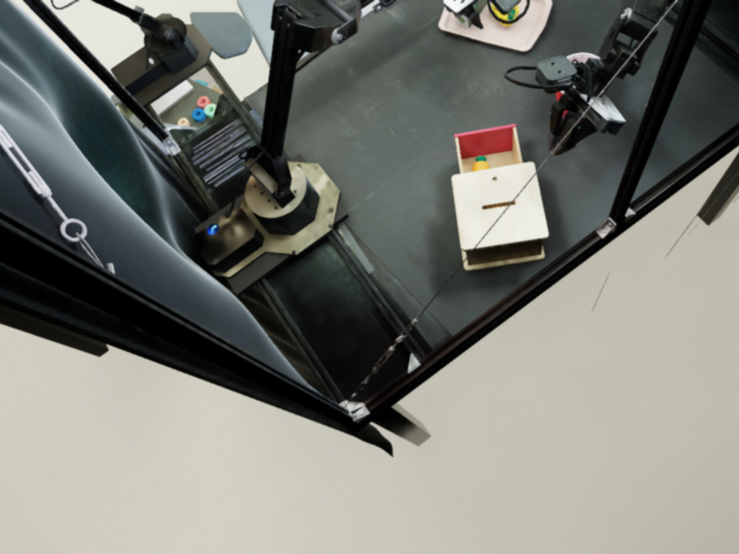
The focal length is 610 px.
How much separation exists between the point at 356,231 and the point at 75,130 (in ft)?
1.710

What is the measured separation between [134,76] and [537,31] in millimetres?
905

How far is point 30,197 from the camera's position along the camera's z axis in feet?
1.532

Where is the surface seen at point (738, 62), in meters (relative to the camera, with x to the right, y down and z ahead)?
(0.737, -0.428, 1.178)

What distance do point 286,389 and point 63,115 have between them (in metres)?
0.520

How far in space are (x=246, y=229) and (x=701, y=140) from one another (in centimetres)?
89.4

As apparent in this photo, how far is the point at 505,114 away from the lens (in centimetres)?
125.0

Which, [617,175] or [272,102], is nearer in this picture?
[272,102]

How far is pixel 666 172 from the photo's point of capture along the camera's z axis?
44.63 inches

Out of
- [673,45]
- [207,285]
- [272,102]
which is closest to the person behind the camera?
[673,45]

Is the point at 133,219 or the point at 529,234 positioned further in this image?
the point at 529,234

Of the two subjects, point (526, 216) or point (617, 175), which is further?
point (617, 175)

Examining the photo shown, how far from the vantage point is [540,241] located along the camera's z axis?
3.480 feet

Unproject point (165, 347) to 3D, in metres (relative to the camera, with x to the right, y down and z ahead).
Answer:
(-0.176, 0.061, 0.536)

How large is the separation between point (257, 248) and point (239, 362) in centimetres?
62.2

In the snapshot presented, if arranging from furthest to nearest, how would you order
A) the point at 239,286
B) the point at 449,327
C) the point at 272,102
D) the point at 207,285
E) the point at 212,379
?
the point at 239,286 > the point at 449,327 > the point at 272,102 > the point at 207,285 > the point at 212,379

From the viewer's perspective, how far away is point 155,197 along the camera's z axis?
1.136 metres

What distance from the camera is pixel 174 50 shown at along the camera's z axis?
1386 mm

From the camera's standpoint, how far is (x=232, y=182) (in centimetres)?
133.7

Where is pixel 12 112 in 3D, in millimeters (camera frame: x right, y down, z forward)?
(-333, -153, 588)

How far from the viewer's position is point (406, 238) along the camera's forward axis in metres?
1.204

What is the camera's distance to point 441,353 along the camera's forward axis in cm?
109.3

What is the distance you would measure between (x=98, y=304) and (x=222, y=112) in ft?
3.482
